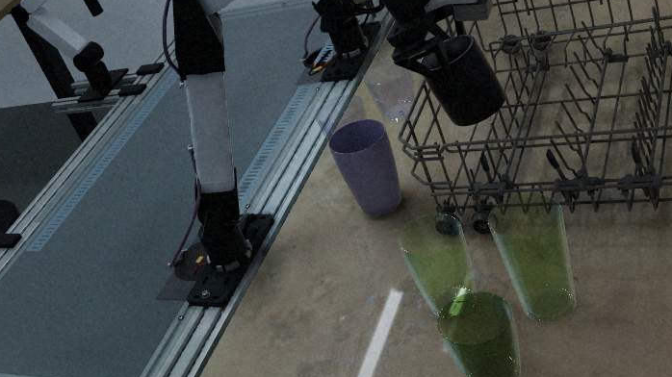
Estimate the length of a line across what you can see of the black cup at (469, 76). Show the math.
Physical span ≈ 8.1 cm
Endpoints: (436, 97), (489, 65)
Span in the image = √((489 - 436)² + (97 - 65)²) = 62 px
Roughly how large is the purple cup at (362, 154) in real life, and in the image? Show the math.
Physical span ≈ 14.5 cm
Endpoints: (352, 122), (382, 214)
Span in the image = √((382 - 352)² + (214 - 122)²) = 97 px
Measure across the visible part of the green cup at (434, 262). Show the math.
Physical span ≈ 7.5 cm
Endpoints: (411, 274), (467, 247)
Span in the image = √((467 - 411)² + (274 - 247)²) = 62 px
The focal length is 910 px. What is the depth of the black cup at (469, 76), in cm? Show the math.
Distance = focal length · physical span / span in the image = 910 · 8.1 / 62 = 118.9 cm
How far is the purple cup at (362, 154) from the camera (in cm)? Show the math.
Distance = focal length · physical span / span in the image = 910 · 14.5 / 97 = 136.0 cm
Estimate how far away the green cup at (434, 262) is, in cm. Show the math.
Distance = focal length · physical span / span in the image = 910 · 7.5 / 62 = 110.1 cm
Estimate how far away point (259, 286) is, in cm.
134.3
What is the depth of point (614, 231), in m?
1.16
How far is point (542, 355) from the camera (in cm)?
104.0
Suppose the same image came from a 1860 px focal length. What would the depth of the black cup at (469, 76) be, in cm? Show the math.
Distance = focal length · physical span / span in the image = 1860 · 8.1 / 62 = 243.0 cm
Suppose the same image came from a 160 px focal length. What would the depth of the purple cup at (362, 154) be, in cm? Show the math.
Distance = focal length · physical span / span in the image = 160 · 14.5 / 97 = 23.9 cm
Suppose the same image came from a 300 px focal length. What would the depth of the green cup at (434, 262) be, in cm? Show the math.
Distance = focal length · physical span / span in the image = 300 · 7.5 / 62 = 36.3 cm
